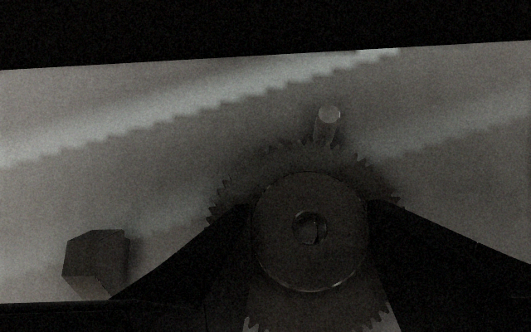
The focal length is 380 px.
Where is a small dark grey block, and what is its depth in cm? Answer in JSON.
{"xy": [95, 256], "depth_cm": 10.6}
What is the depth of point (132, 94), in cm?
15.3
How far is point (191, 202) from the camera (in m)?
0.14
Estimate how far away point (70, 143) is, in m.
0.15
